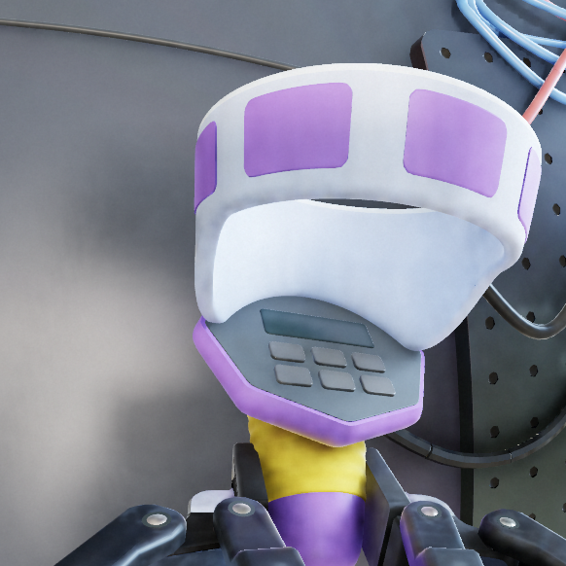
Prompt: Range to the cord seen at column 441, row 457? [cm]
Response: 23 centimetres.

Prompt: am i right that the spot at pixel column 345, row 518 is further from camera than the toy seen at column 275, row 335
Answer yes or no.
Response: No.

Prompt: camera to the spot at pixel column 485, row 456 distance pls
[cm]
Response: 24 centimetres.

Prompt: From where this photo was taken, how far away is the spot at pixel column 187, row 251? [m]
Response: 0.23 metres.

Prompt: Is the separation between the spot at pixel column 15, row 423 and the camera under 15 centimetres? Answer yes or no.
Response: No.

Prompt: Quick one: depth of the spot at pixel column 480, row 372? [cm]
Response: 25 centimetres.

